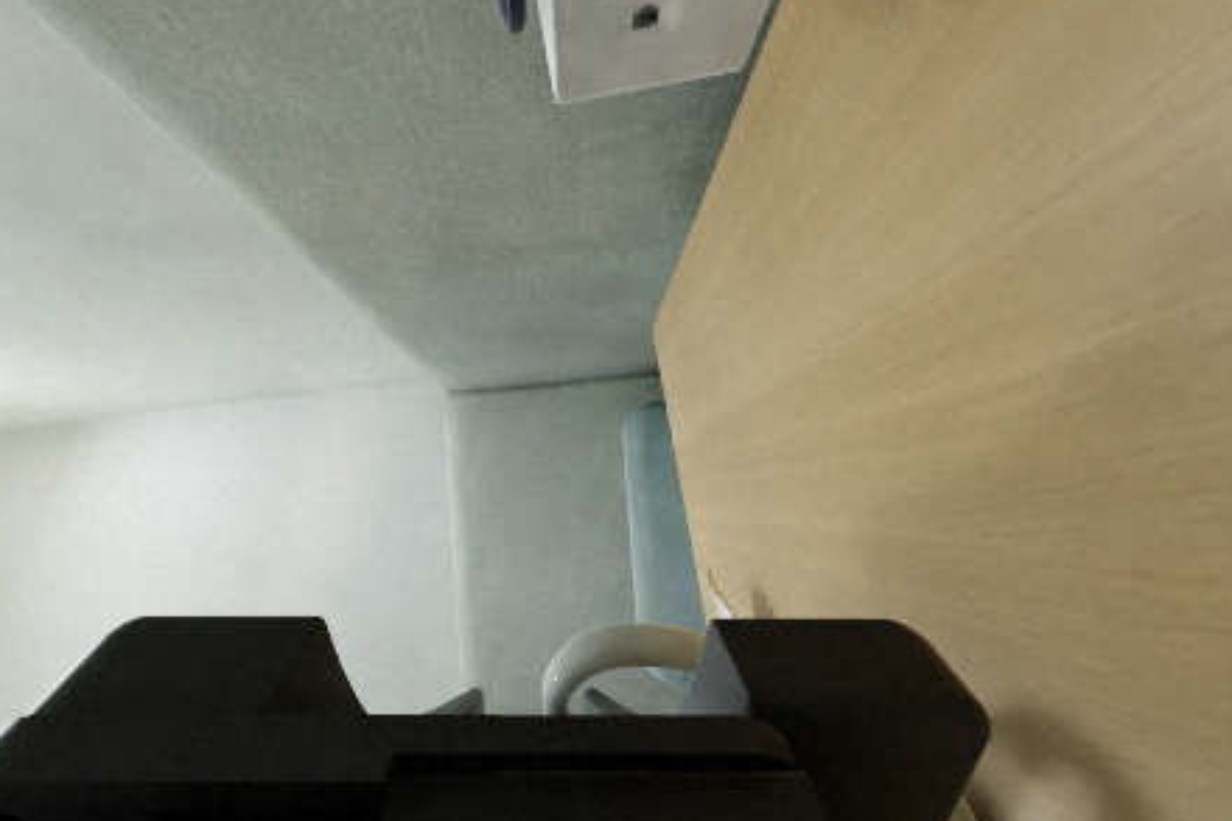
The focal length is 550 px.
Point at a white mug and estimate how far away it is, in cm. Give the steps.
Pixel: (589, 654)
Opposite edges: (543, 684), (696, 631)
Apparent size = √((696 - 543)² + (684 - 631)²) = 162 px
True size ≈ 4.4 cm
Depth = focal length · true size / apparent size = 550 · 4.4 / 162 = 14.9 cm
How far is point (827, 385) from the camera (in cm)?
18.5
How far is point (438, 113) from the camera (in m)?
0.344
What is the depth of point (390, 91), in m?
0.323
